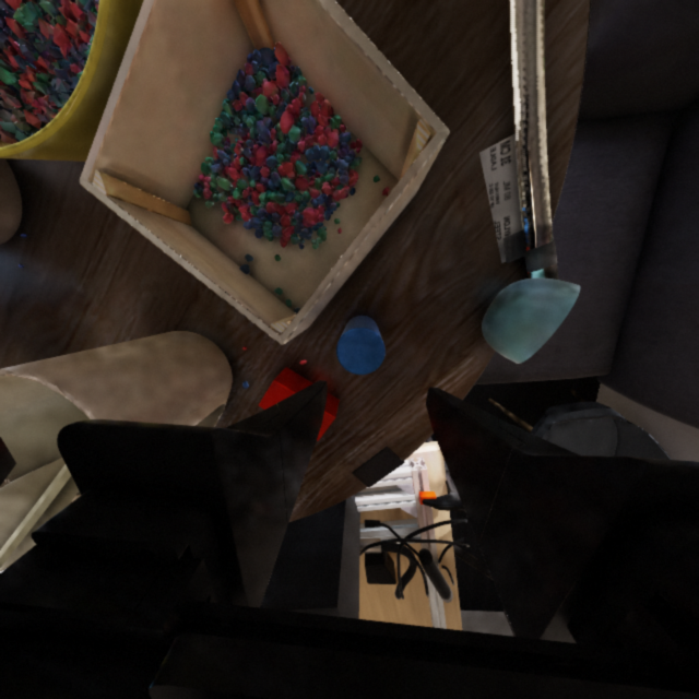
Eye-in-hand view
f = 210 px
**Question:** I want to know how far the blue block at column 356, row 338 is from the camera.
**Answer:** Depth: 12.2 centimetres.

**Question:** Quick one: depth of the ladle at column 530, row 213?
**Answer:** 14.0 centimetres or so.

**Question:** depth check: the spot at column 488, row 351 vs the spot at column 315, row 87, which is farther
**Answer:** The more distant is the spot at column 488, row 351.

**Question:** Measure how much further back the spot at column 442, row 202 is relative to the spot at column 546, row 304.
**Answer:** Looks like 3.4 centimetres.

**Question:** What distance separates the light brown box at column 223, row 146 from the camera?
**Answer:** The light brown box at column 223, row 146 sits about 14.6 centimetres away.

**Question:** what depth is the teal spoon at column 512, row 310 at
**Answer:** The depth is 12.9 centimetres.

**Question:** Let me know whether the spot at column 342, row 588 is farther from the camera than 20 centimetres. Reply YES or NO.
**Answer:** YES

